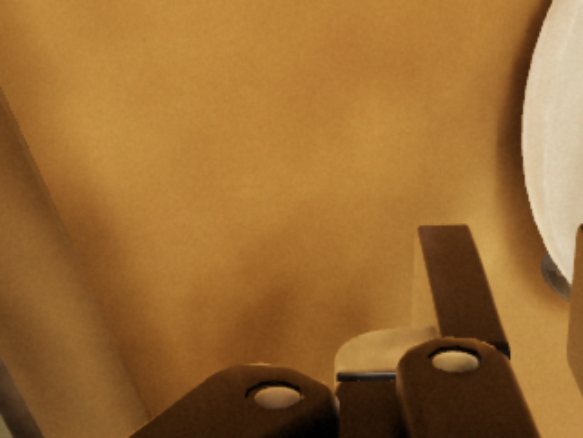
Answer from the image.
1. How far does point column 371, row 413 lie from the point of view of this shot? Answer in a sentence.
The camera is 12.5 cm from point column 371, row 413.
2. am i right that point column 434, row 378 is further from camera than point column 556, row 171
no
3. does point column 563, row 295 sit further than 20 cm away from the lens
yes
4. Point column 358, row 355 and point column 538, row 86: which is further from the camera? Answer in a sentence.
Point column 538, row 86, it's more distant.
